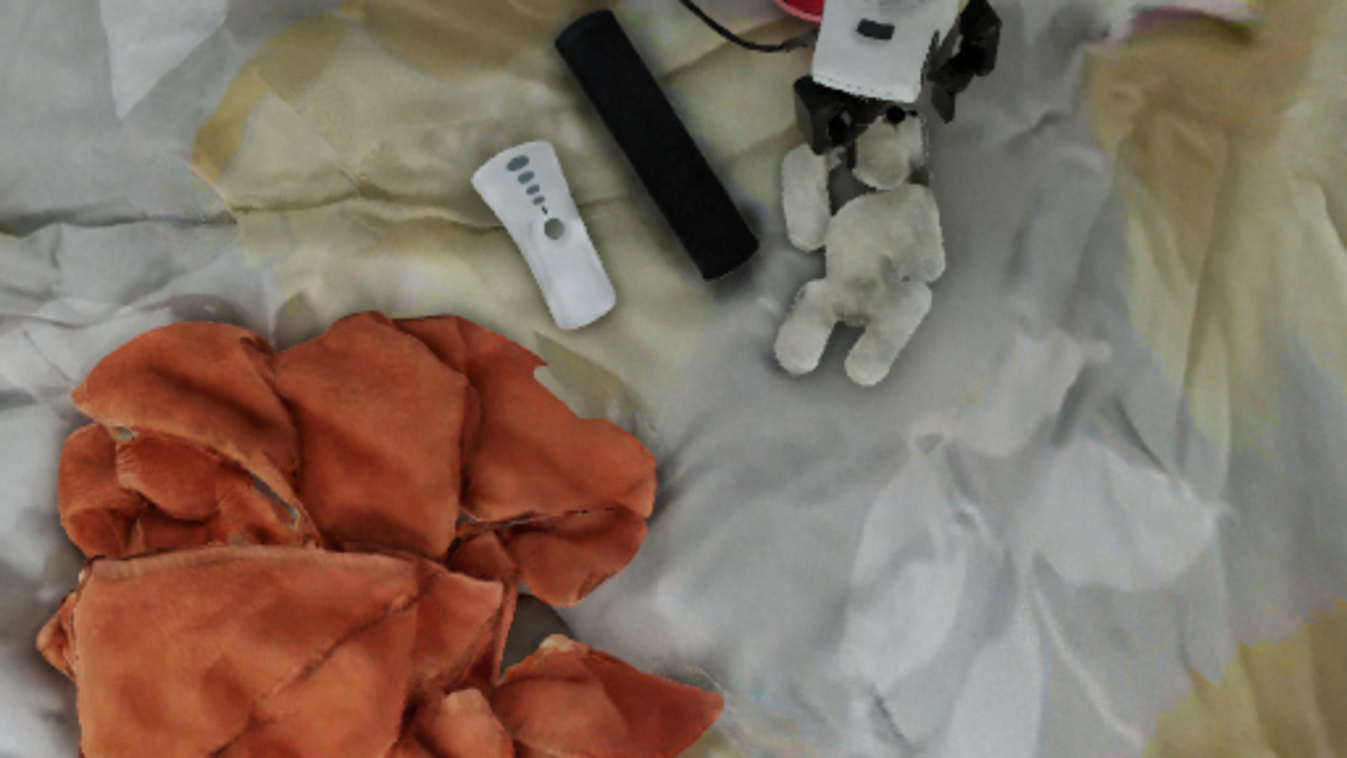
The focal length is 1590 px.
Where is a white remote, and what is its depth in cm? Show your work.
Location: (532, 225)
Endpoints: (505, 150), (590, 321)
Span in pixels = sqrt((590 - 505)**2 + (321 - 150)**2) = 191 px
Real span ~ 13.3 cm
Depth = focal length * real span / span in pixels = 1590 * 13.3 / 191 = 110.7 cm
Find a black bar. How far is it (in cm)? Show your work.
Location: (603, 56)
Endpoints: (576, 18), (736, 269)
Span in pixels = sqrt((736 - 576)**2 + (269 - 18)**2) = 298 px
Real span ~ 21.4 cm
Depth = focal length * real span / span in pixels = 1590 * 21.4 / 298 = 114.2 cm
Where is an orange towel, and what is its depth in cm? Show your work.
Location: (345, 627)
Endpoints: (66, 534), (646, 534)
Span in pixels = 646 - 66 = 580 px
Real span ~ 39.6 cm
Depth = focal length * real span / span in pixels = 1590 * 39.6 / 580 = 108.6 cm
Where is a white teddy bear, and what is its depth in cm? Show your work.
Location: (872, 225)
Endpoints: (792, 241), (941, 247)
Span in pixels = sqrt((941 - 792)**2 + (247 - 241)**2) = 149 px
Real span ~ 10.8 cm
Depth = focal length * real span / span in pixels = 1590 * 10.8 / 149 = 115.2 cm
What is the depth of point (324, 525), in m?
1.071
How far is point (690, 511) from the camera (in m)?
1.140
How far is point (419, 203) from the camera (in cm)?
112.2
